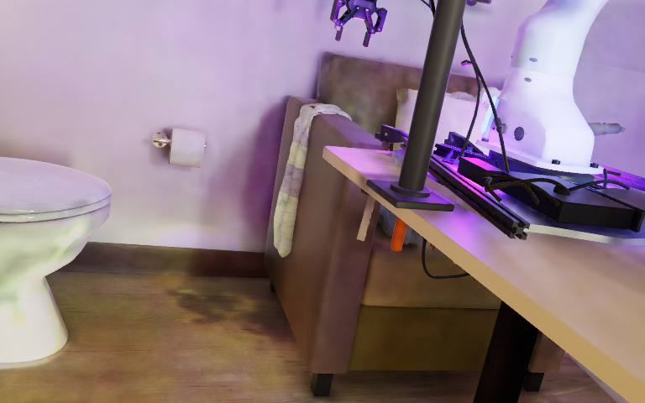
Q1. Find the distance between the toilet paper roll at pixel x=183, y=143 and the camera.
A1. About 1.93 m

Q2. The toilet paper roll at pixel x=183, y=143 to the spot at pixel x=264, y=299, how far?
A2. About 0.61 m

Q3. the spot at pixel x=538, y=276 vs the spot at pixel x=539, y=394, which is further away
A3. The spot at pixel x=539, y=394

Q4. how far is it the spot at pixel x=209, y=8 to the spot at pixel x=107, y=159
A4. About 0.59 m

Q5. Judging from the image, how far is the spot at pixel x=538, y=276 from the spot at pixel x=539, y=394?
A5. About 1.38 m

